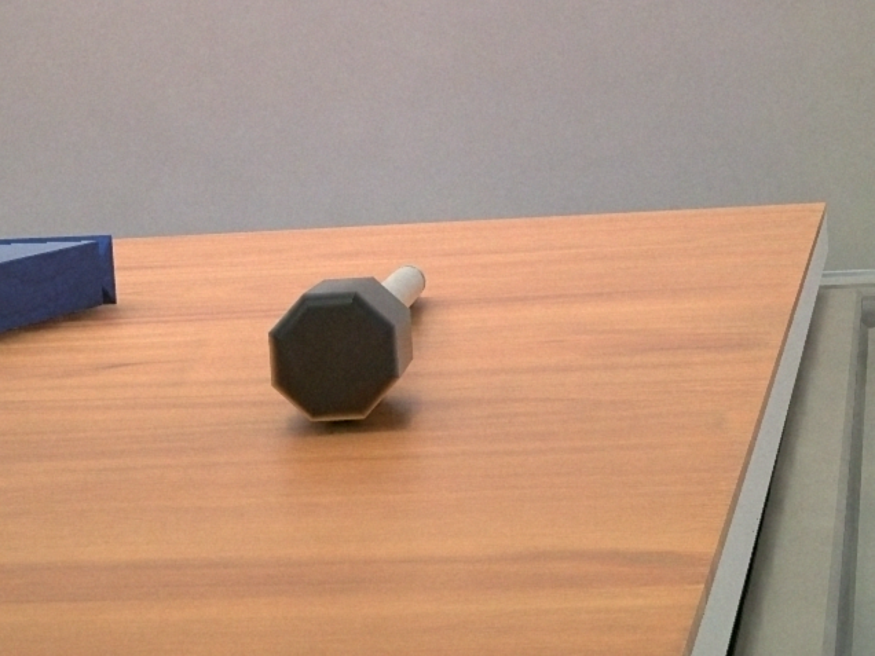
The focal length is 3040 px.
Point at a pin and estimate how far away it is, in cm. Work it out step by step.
Pixel: (340, 326)
Endpoints: (305, 291), (400, 376)
Span in pixels = √((400 − 305)² + (376 − 291)²) = 127 px
Real span ≈ 1.6 cm
Depth = focal length × real span / span in pixels = 3040 × 1.6 / 127 = 38.3 cm
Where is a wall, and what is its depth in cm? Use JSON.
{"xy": [54, 274], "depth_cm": 54.4}
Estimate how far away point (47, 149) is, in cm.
79.8
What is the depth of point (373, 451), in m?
0.360
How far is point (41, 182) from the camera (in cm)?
79.9
